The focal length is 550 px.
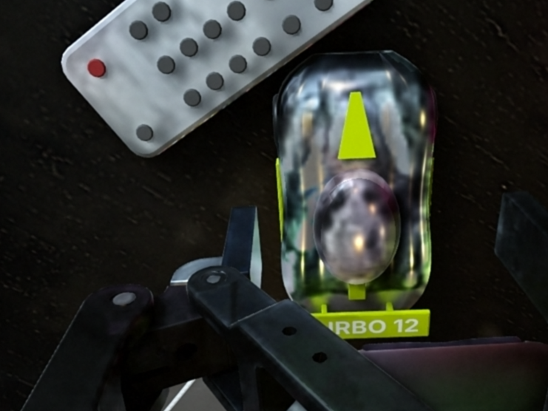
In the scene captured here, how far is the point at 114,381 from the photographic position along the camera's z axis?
9.9 centimetres

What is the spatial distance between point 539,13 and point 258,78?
9.3 centimetres

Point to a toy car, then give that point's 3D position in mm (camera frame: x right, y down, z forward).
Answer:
(352, 269), at (26, 22, 185)

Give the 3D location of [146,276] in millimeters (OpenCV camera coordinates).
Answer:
(-52, 29, 228)

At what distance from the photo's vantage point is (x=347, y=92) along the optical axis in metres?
0.174

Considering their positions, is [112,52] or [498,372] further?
[112,52]

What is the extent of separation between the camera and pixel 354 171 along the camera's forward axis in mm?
178

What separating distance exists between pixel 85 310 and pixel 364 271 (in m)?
0.100

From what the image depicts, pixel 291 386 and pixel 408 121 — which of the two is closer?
pixel 291 386

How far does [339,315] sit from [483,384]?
4.01 inches

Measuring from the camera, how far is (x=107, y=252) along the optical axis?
0.224m

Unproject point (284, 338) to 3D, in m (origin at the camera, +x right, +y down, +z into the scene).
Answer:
(0.002, 0.023, 0.095)

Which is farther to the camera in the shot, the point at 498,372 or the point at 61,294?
the point at 61,294

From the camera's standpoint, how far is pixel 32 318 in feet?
0.787

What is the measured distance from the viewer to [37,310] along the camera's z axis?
0.781 ft

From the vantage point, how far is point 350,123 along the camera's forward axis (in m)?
0.174

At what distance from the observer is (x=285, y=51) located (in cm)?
17.6
